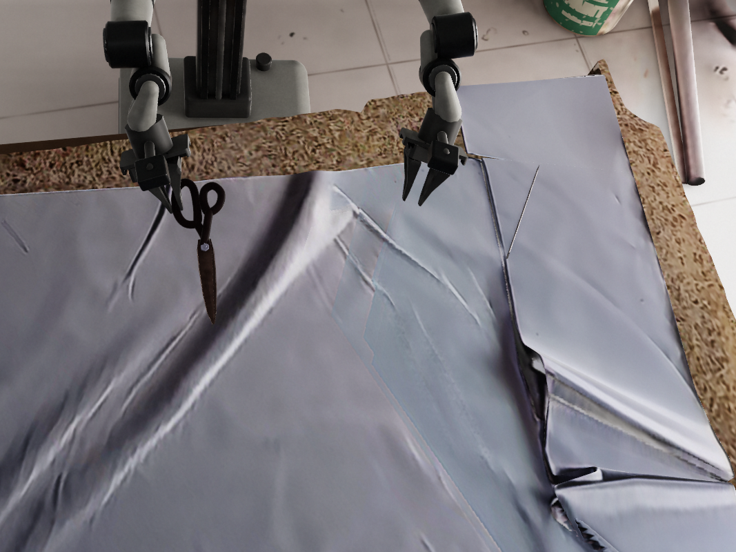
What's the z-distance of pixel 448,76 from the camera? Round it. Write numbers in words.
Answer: one hundred forty centimetres
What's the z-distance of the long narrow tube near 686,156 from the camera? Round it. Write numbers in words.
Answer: two hundred seventy-eight centimetres
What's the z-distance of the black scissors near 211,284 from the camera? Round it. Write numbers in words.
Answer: one hundred forty-one centimetres
